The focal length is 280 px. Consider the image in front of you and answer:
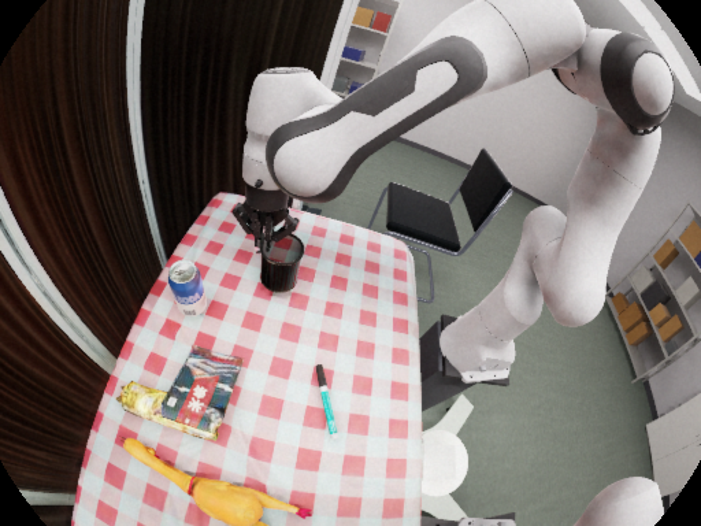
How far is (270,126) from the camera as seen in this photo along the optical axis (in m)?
0.319

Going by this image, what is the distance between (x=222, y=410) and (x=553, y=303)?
54.4 centimetres

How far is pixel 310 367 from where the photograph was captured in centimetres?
50.7

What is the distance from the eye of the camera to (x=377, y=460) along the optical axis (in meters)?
0.412

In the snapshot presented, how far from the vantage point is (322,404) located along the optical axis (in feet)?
1.522

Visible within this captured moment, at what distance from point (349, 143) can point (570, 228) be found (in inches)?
13.25

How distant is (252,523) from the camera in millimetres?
261

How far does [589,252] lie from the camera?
293 mm

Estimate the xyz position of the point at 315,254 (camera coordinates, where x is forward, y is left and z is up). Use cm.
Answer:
(71.2, 9.0, 2.3)

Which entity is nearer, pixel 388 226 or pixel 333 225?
pixel 333 225

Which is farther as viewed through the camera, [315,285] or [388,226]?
[388,226]

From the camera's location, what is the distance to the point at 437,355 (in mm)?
612

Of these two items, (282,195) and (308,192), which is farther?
(282,195)

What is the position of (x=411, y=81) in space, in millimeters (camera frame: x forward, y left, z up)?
(203, -54, 159)

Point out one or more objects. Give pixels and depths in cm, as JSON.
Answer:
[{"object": "gold snack bag", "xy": [141, 399], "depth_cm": 33.8}, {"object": "orange rubber chicken", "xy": [233, 511], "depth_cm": 25.1}, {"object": "black mesh pen cup", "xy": [285, 266], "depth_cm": 51.4}, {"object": "green marker", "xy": [326, 404], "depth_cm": 45.2}]

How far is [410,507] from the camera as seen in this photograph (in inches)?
14.04

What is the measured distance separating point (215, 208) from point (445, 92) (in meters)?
0.697

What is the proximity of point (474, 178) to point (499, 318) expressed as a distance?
1.176m
